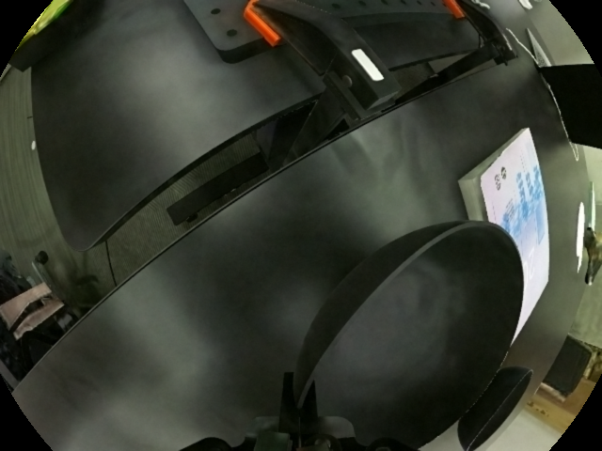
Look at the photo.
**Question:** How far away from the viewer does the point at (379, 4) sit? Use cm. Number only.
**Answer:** 11.3

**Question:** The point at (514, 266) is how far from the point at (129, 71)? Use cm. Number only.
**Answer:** 27.8

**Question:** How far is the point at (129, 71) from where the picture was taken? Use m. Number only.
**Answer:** 0.094

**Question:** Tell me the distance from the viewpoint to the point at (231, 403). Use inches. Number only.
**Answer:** 5.7

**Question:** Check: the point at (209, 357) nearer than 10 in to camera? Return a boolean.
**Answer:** True

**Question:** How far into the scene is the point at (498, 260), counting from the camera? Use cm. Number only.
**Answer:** 11.5

